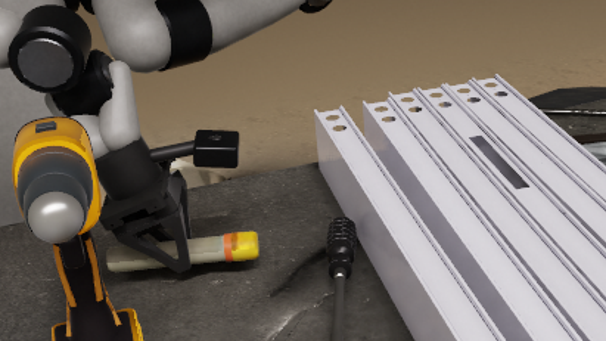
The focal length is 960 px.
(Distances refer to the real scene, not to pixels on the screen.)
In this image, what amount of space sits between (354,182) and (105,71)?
0.275m

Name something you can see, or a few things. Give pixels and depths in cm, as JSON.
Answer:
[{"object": "grey tube", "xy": [220, 251], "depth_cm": 98.0}]

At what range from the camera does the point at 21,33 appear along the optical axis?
85.7 centimetres

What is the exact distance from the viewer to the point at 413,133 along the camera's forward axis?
43.05 inches

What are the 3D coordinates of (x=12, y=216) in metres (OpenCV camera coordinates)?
(-0.366, 0.059, 1.262)

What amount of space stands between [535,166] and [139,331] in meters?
0.439

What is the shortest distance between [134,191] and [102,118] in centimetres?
7.3

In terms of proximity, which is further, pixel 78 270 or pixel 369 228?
pixel 369 228

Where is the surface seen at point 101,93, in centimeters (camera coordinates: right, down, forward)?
(-18.5, -7.0, 91.4)

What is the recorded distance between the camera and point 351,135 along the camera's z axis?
1111 millimetres

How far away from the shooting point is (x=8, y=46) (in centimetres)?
86.6

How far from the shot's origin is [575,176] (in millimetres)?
961

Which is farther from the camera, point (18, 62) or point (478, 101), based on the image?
point (478, 101)

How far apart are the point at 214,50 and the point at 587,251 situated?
572 millimetres

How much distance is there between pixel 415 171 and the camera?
1.002 meters

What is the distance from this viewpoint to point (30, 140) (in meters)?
0.743

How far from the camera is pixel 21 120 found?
47.84 inches

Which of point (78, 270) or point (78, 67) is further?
point (78, 67)
